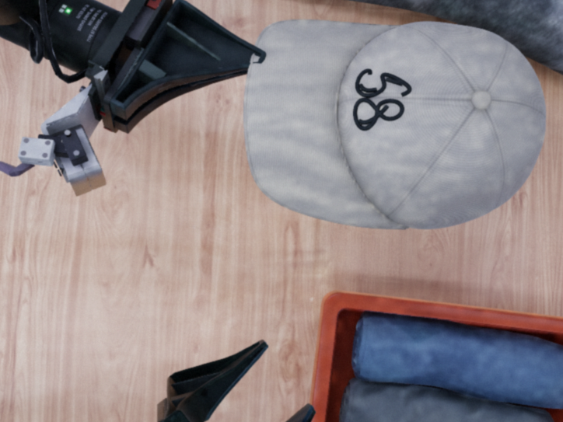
1. How far is the beige cap at [407, 124] from me, looking through this camera? (in centimeters) No need to be exact.
Approximately 55 centimetres.
2. How far away does the spot at pixel [249, 309] sit from the point where this was shot? (in centimeters) No need to be exact.
Approximately 81 centimetres.
3. Tell me the distance between the camera and the spot at pixel [159, 77]. (in centimeters) No need to be exact.
Approximately 54 centimetres.
4. Distance of the spot at pixel [276, 130] from the lens? (in centimeters) No need to be exact.
Approximately 56 centimetres.
5. So how far away from us is the spot at pixel [109, 168] in this picture? (in centimeters) No need to be exact.
Approximately 81 centimetres.
6. Camera-to-spot at pixel [398, 3] range? (in centimeters) No need to be exact.
Approximately 79 centimetres.
7. From this vantage point, how far off is the spot at pixel [519, 381]? (in centimeters) No need to be exact.
Approximately 74 centimetres.
